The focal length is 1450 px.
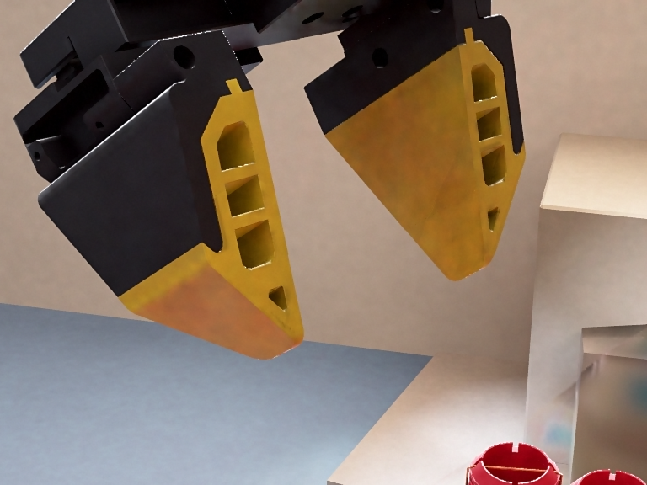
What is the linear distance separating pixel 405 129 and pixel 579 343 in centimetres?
168.9

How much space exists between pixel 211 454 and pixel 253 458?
6.5cm

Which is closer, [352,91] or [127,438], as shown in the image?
[352,91]

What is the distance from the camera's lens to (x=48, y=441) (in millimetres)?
2227

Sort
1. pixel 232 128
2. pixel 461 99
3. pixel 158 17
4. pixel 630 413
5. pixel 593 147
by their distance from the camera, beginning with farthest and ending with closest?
pixel 593 147
pixel 630 413
pixel 461 99
pixel 158 17
pixel 232 128

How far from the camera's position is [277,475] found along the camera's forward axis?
7.042 feet

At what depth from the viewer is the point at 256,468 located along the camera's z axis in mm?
2162

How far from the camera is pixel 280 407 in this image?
2.31 metres

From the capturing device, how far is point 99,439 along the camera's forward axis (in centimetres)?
223.3

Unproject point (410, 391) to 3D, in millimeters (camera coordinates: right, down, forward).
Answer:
(140, 241, 2333)

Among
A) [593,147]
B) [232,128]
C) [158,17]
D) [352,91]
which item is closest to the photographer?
[232,128]

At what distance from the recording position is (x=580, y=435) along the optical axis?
2.03m

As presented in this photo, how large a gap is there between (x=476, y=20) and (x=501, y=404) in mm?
1944

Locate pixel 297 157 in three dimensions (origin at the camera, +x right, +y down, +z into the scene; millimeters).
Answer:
(-42, -138, 2357)

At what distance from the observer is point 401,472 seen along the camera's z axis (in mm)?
2133

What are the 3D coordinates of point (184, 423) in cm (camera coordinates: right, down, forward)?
(-21.7, 28.4, 227.3)

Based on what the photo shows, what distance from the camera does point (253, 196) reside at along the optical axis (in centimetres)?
33.7

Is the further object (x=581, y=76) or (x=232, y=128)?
(x=581, y=76)

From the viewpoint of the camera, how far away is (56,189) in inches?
13.80

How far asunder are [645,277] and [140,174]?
1.73 m

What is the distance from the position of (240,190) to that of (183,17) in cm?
5.1

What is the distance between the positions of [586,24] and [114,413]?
946 mm

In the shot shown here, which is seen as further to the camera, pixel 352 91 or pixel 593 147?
pixel 593 147
